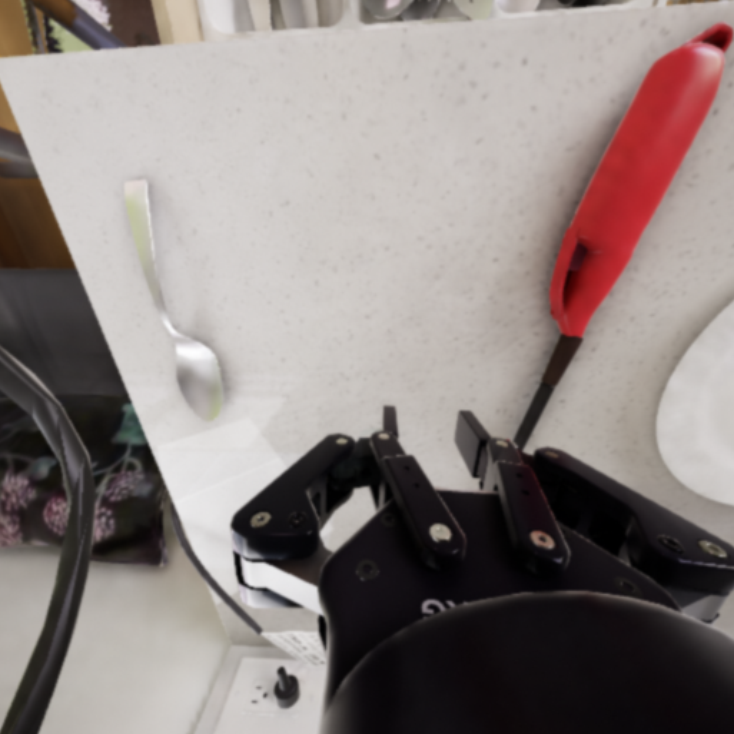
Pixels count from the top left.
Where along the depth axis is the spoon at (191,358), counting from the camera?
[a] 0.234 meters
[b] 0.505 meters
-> a
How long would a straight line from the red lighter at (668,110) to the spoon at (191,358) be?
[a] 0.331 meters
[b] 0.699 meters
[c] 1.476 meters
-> a
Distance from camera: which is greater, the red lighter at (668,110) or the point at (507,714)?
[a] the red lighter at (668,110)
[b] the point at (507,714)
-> a
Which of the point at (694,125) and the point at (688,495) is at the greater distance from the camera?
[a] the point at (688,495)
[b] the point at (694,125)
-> a
